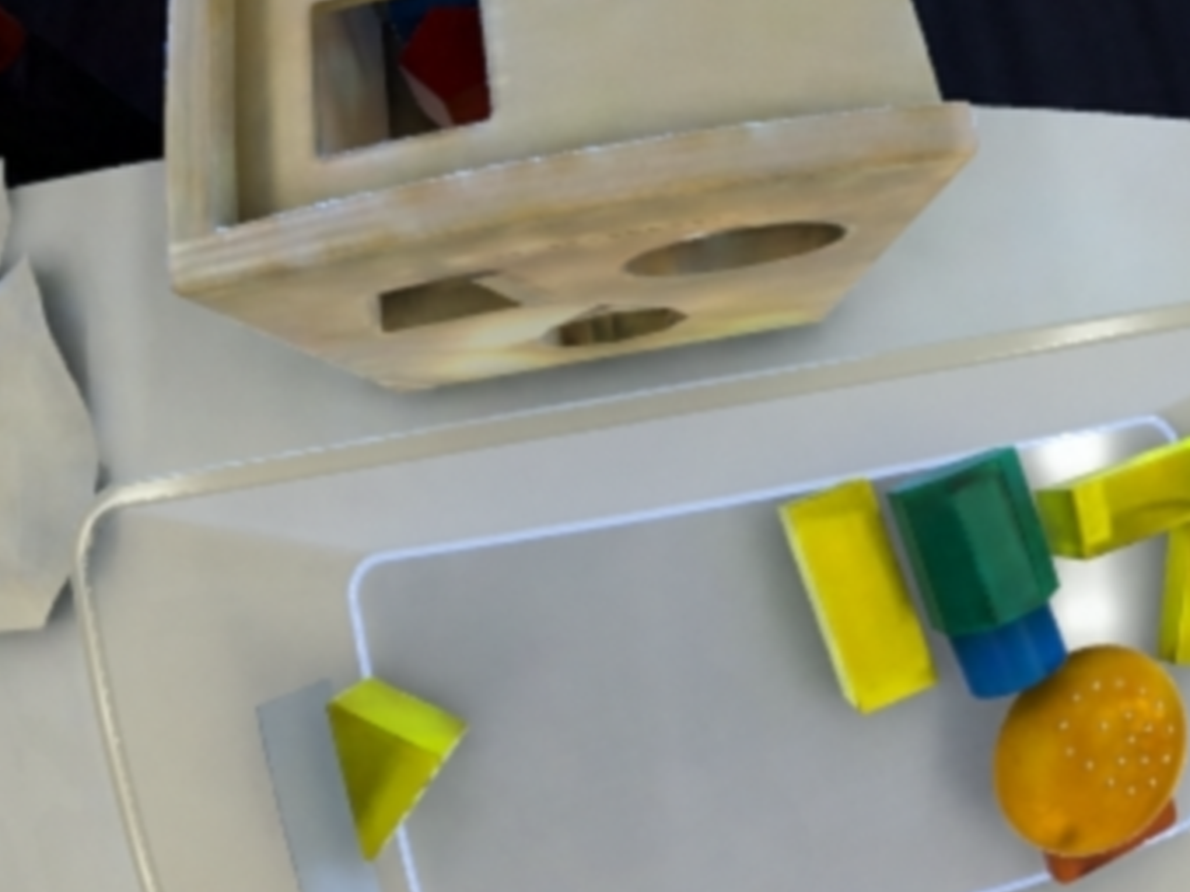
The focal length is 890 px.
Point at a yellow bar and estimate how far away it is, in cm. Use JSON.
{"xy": [862, 624], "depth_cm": 24.4}
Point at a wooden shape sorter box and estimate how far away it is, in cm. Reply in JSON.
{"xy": [677, 29], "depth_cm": 15.0}
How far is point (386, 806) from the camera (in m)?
0.225
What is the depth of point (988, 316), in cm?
27.8
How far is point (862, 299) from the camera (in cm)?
27.9
